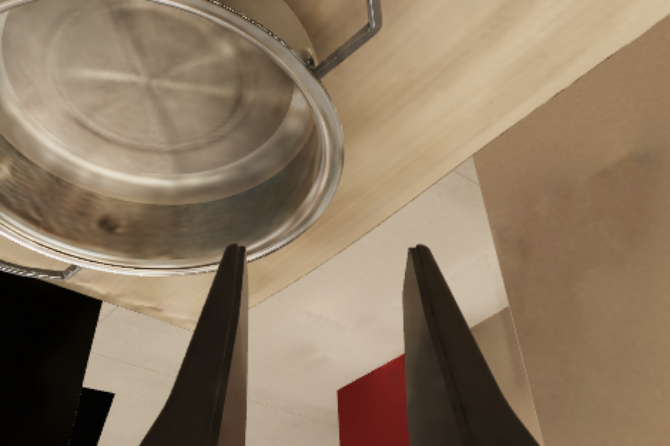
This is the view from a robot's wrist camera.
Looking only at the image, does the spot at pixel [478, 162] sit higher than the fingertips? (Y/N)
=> Y.
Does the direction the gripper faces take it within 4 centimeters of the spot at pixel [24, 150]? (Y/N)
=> N.
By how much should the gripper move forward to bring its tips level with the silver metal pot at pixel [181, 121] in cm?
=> 8
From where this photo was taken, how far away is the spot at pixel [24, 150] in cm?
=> 19
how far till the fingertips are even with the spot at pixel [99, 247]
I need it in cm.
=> 6
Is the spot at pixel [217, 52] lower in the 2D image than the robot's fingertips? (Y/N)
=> N.
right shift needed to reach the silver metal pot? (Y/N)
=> N.
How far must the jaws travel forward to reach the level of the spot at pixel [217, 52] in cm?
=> 8
